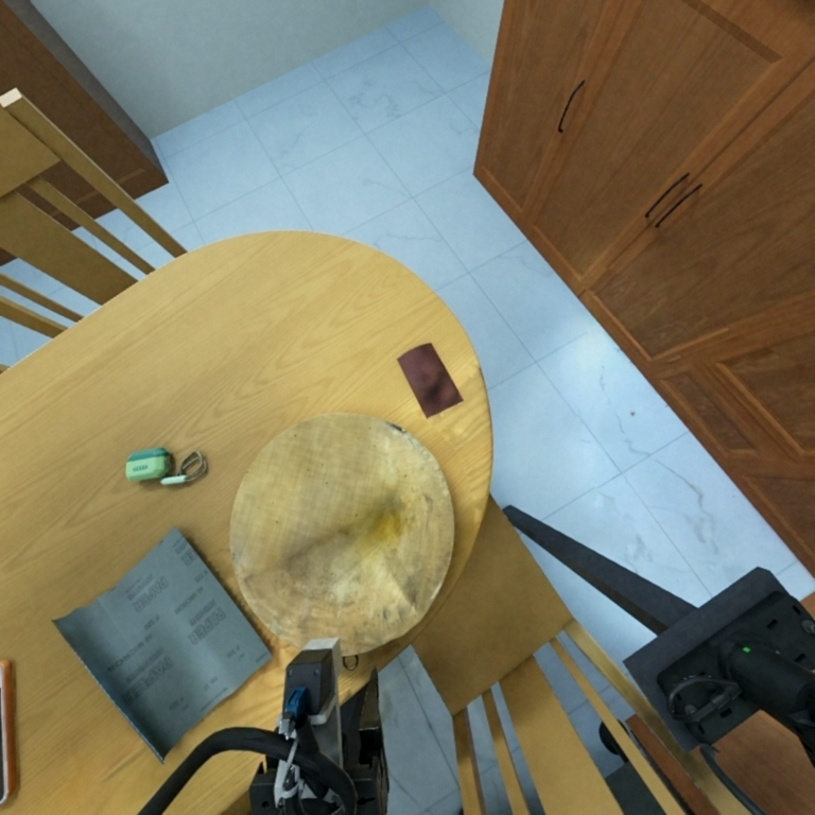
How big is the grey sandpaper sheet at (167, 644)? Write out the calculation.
Real size ≈ 22.8 cm
Endpoints: (118, 581), (214, 705)
Size in pixels = sqrt((214 - 118)^2 + (705 - 581)^2) = 157 px
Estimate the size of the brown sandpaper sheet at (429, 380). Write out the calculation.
Real size ≈ 11.7 cm
Endpoints: (413, 347), (445, 410)
Size in pixels = sqrt((445 - 413)^2 + (410 - 347)^2) = 71 px
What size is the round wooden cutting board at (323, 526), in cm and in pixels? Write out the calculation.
Real size ≈ 30.2 cm
Endpoints: (238, 490), (444, 578)
Size in pixels = sqrt((444 - 238)^2 + (578 - 490)^2) = 224 px
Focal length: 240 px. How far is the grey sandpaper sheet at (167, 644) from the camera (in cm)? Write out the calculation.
Distance = focal length * real size / size in pixels = 240 * 22.8 / 157 = 34.9 cm
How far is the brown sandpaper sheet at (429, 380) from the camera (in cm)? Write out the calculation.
Distance = focal length * real size / size in pixels = 240 * 11.7 / 71 = 39.5 cm
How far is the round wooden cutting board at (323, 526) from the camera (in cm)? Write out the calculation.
Distance = focal length * real size / size in pixels = 240 * 30.2 / 224 = 32.4 cm
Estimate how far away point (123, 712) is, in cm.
30.6
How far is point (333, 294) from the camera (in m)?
0.447
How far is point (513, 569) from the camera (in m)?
0.634
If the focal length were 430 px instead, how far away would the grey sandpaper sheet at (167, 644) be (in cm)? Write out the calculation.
Distance = focal length * real size / size in pixels = 430 * 22.8 / 157 = 62.4 cm
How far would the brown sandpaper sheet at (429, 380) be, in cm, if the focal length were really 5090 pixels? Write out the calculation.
Distance = focal length * real size / size in pixels = 5090 * 11.7 / 71 = 838.8 cm
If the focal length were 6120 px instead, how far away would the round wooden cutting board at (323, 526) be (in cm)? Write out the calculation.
Distance = focal length * real size / size in pixels = 6120 * 30.2 / 224 = 825.1 cm
